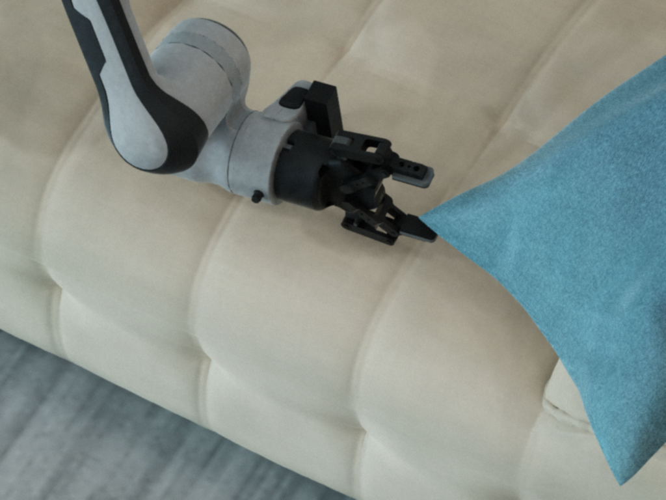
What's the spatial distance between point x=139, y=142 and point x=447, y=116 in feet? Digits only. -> 1.3
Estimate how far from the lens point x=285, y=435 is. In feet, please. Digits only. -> 9.6
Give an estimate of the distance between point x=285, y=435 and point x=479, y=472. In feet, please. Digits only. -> 0.9
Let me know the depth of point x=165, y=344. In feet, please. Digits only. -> 9.6
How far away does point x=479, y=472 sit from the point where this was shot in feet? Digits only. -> 9.0
